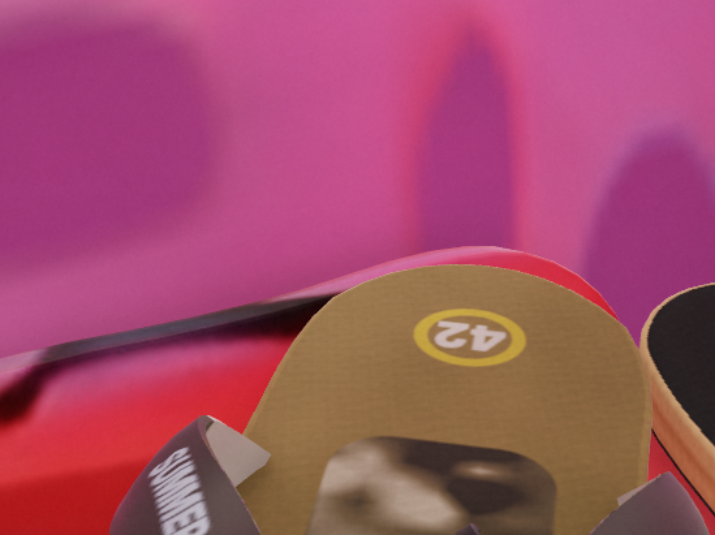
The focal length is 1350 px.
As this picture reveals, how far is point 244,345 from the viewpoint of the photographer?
1.067 feet

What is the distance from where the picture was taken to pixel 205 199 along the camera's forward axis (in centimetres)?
33.5

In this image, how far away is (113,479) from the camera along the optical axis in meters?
0.30

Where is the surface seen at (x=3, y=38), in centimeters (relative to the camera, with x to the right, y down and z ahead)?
(-7.9, -5.1, 29.9)

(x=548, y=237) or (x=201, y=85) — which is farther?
(x=548, y=237)

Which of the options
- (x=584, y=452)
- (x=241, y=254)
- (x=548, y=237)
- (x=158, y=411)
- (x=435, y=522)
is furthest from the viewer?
(x=548, y=237)

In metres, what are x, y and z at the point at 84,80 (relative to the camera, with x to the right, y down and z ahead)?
(-0.063, -0.043, 0.311)

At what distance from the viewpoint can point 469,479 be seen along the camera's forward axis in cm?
25.9

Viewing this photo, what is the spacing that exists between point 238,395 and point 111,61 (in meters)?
0.08

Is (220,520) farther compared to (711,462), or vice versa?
(711,462)

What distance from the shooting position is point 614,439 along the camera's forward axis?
27.2 cm

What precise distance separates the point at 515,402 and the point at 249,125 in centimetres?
10.4

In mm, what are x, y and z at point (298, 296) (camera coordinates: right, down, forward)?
(-15, 7, 342)

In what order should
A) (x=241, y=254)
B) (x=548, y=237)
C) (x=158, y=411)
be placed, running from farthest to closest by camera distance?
(x=548, y=237), (x=241, y=254), (x=158, y=411)

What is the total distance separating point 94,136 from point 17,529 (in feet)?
0.30

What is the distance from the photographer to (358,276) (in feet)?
1.15

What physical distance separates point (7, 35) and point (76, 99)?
2.2 centimetres

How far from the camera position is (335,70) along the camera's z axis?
13.79 inches

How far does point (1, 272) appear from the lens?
307mm

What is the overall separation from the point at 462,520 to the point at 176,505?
0.07m

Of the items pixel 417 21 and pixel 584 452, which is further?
pixel 417 21

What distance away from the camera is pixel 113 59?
31.4 cm

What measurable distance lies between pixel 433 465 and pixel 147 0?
5.17 inches
